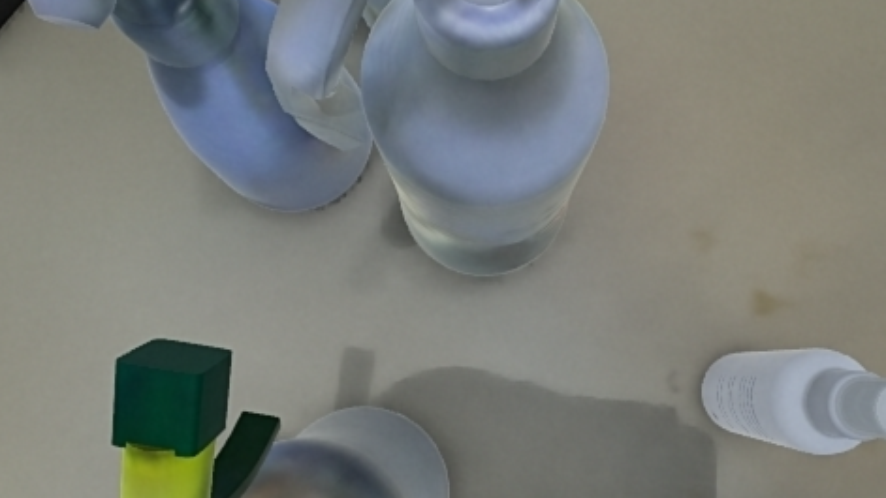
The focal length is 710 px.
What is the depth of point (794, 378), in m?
0.240
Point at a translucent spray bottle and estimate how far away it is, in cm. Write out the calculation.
Location: (439, 151)
Edge pixels: (368, 128), (599, 134)
Apparent size = √((599 - 368)² + (134 - 128)²) = 231 px
Real size ≈ 6.4 cm
Depth = focal length · real size / apparent size = 710 · 6.4 / 231 = 19.7 cm
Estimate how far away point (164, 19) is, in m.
0.197
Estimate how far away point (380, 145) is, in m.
0.198
